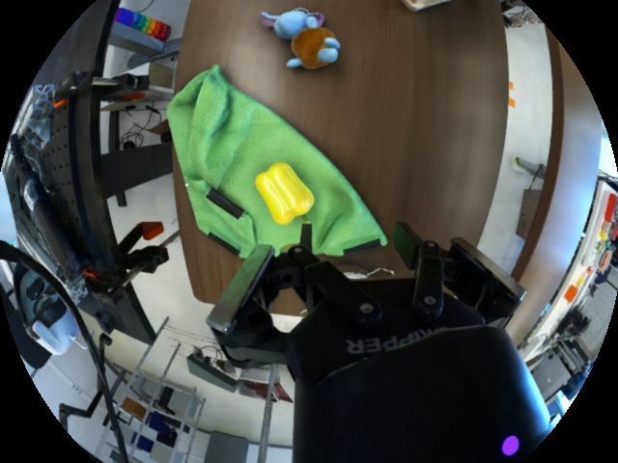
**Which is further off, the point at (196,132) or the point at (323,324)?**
point at (196,132)

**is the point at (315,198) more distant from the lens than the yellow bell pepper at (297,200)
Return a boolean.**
true

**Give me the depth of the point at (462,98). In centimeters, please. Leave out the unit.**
18.6

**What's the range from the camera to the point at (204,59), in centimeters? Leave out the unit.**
17.7

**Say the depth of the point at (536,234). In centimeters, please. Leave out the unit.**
12.4

